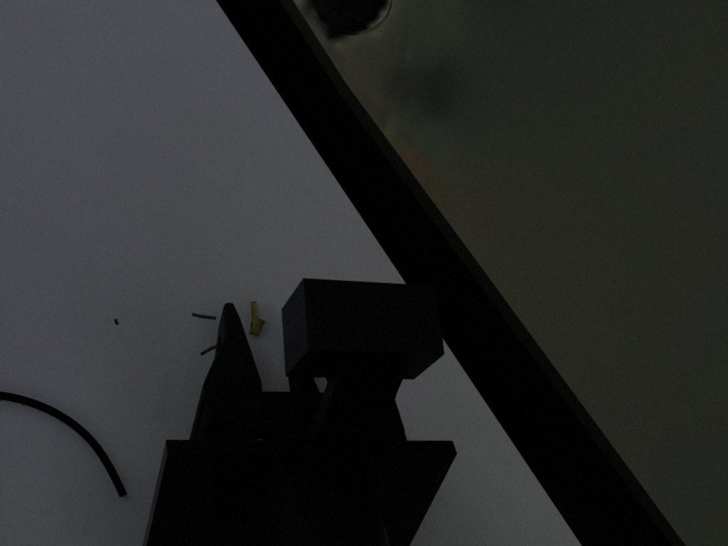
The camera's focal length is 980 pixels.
Camera-to-point (331, 434) range, in centimetres?
30.0 centimetres.
Camera-to-point (421, 352) range, in centimetres?
28.6 centimetres.
Camera-to-point (433, 355) range, in centimetres?
28.9 centimetres.
Camera-to-point (347, 368) range, in centimetres?
28.1 centimetres.
Camera-to-point (432, 323) range, in centimetres?
29.2 centimetres.
Camera-to-point (320, 495) range, in centimetres?
32.2 centimetres.
What is the direct line distance between point (432, 323) and point (331, 434), in centimetres?
4.6 centimetres.
